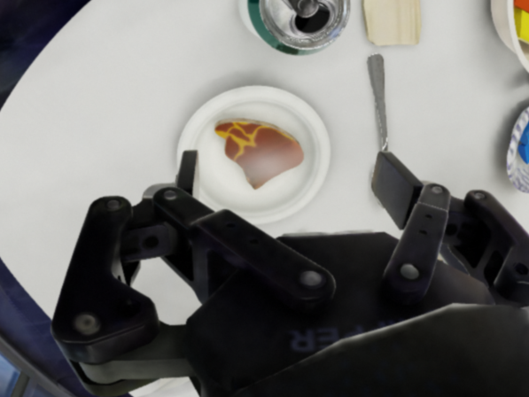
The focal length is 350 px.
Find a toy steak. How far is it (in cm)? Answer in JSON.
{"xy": [274, 144], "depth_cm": 33.3}
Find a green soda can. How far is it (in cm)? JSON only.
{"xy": [286, 10], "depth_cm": 18.7}
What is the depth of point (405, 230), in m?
0.089
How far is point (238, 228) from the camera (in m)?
0.090
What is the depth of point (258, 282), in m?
0.077
